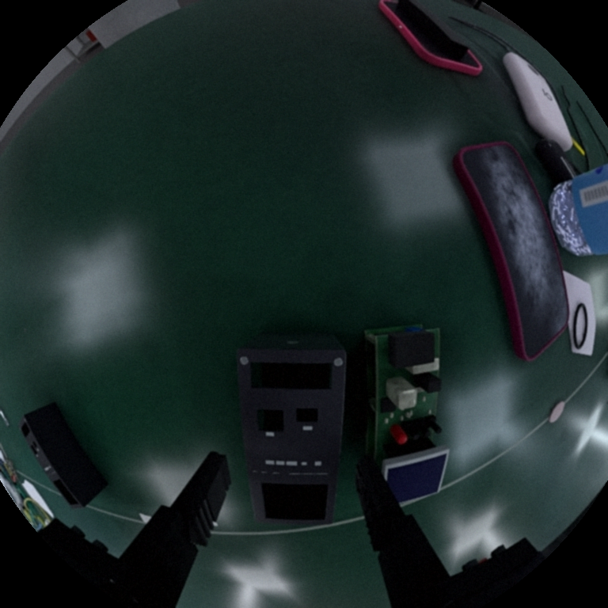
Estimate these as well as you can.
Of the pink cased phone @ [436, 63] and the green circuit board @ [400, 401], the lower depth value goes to the green circuit board.
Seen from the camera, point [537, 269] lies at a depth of 11.6 centimeters.
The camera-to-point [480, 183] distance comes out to 11.5 centimeters.
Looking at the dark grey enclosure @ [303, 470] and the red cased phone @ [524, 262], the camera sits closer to the dark grey enclosure.
